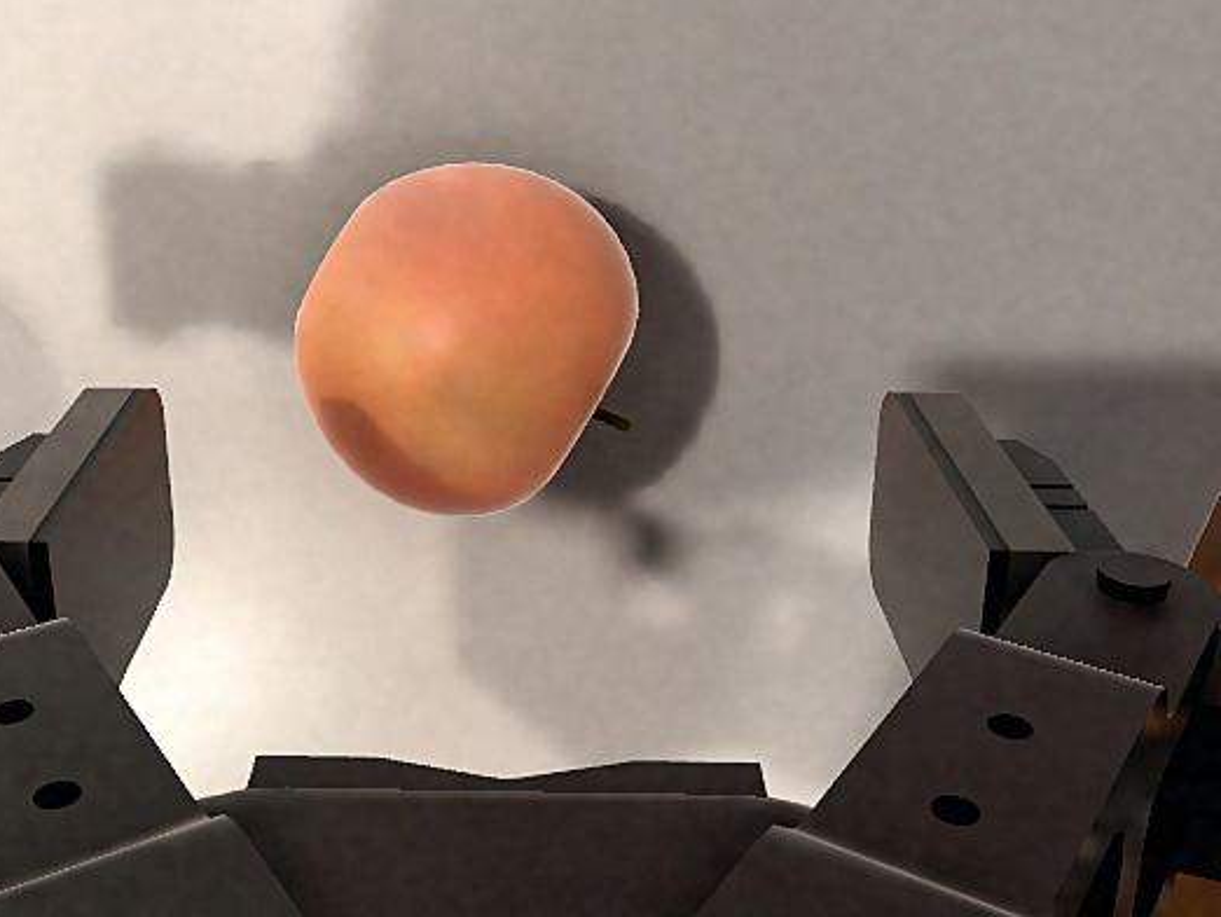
Quick check: width of the orange-red fruit at column 461, row 368? [centimetres] Round it. Spell it out.
Four centimetres
